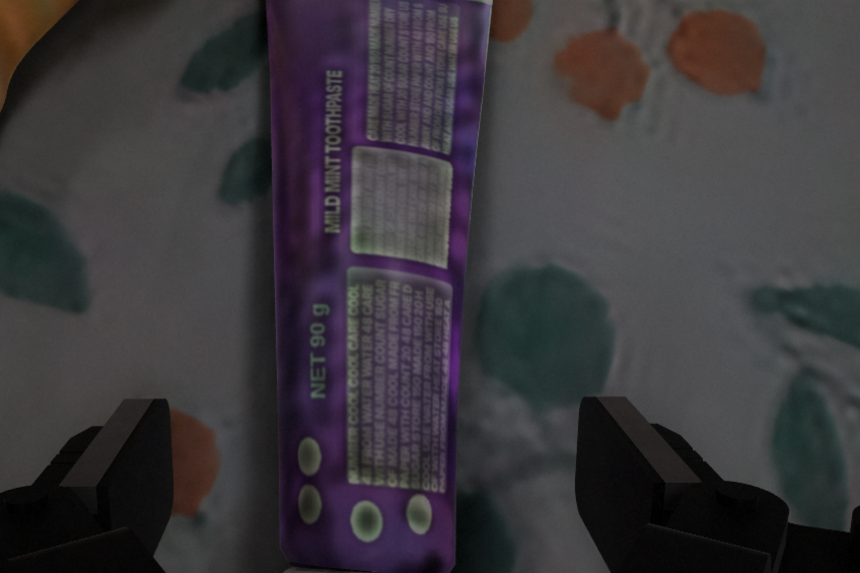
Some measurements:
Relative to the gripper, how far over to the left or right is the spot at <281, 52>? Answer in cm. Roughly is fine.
left by 2
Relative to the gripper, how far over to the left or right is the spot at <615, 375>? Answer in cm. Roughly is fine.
right by 5
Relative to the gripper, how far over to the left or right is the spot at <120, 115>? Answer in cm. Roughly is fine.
left by 5
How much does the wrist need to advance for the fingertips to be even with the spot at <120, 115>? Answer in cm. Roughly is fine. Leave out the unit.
5
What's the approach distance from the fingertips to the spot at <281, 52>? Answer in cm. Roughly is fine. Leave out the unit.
5
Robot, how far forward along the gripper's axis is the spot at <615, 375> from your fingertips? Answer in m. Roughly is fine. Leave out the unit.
0.03
